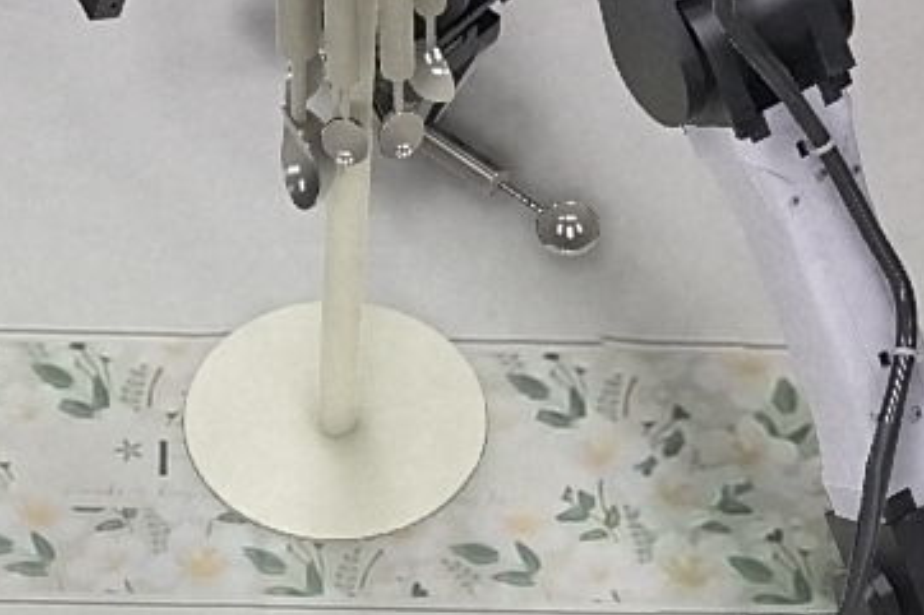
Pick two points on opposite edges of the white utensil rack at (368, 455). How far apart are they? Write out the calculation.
Real span ≈ 13.4 cm
Edges: (184, 438), (423, 322)
Span in the image = √((423 - 184)² + (438 - 322)²) = 266 px
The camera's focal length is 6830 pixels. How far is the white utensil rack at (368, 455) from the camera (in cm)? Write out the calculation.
Depth = focal length · real span / span in the image = 6830 · 13.4 / 266 = 344.1 cm
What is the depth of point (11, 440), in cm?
325.7
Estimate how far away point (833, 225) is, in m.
3.005
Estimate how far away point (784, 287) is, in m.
3.024
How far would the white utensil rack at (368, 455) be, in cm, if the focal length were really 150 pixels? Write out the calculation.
Depth = focal length · real span / span in the image = 150 · 13.4 / 266 = 7.6 cm
